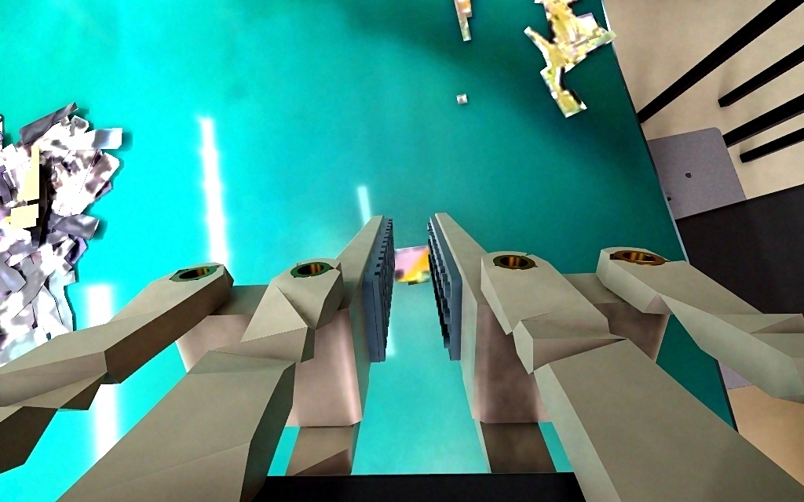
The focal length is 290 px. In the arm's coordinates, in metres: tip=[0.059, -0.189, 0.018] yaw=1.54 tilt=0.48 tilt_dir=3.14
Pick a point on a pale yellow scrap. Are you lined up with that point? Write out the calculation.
Pale yellow scrap: at (31, 180)
Spot straight below the gripper: (412, 253)
Gap right in the image ≈ -0.188 m
Gap up in the image ≈ 0.045 m
Image right, in the arm's axes = (cos(yaw), sin(yaw)) = (cos(1.54), sin(1.54)) = (0.031, 1.000)
Image up, in the arm's axes = (-sin(yaw), cos(yaw)) = (-1.000, 0.031)
Move = gap right × image right + gap up × image up = -0.188 × (0.031, 1.000) + 0.045 × (-1.000, 0.031) = (-0.051, -0.187) m
New position = tip + move = (0.059, -0.189) + (-0.051, -0.187) = (0.008, -0.376) m
Distance to move = √((-0.051)² + (-0.187)²) = 0.194 m
Lined up (within 0.02 m)? 0.194 ≥ 0.02, so no
